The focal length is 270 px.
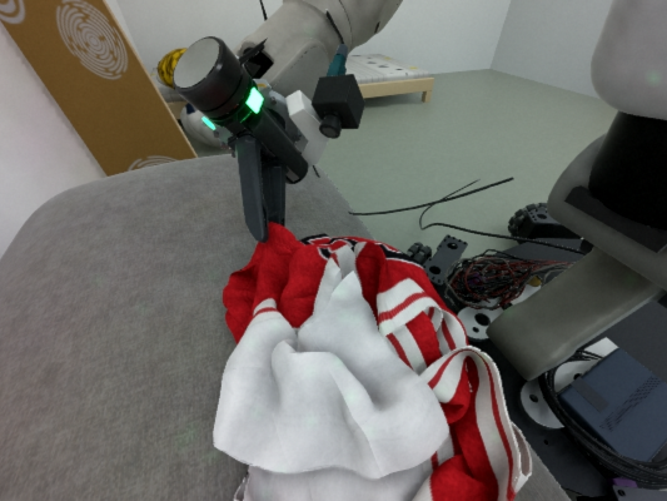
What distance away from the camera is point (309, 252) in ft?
0.612

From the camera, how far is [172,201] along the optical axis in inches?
16.26

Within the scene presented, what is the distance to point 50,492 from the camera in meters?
0.184

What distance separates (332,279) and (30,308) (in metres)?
0.345

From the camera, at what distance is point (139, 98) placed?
32.58 inches

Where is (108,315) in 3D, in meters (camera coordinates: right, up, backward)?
(-0.215, -0.062, -0.278)

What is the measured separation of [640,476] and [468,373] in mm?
404

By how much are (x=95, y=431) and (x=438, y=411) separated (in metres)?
0.239

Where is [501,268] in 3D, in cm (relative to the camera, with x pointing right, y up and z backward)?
(37.4, -4.0, -57.4)

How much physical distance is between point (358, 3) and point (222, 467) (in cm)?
40.0

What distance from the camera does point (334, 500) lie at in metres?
0.125

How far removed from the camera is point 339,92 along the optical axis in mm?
203

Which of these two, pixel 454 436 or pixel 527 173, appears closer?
pixel 454 436

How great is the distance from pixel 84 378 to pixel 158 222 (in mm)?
204

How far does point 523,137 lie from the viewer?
1.554 m

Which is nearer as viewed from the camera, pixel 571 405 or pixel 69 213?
pixel 571 405

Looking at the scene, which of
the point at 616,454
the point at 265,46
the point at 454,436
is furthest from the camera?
the point at 616,454

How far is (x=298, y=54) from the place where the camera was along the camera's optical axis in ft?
0.769

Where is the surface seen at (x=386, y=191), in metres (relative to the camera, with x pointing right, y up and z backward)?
(0.237, 0.259, -1.160)

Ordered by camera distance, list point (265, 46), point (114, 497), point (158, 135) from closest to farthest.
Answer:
point (114, 497) < point (265, 46) < point (158, 135)

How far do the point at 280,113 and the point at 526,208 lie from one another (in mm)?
894

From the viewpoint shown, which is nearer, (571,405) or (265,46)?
(265,46)

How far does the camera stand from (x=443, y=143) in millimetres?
1507
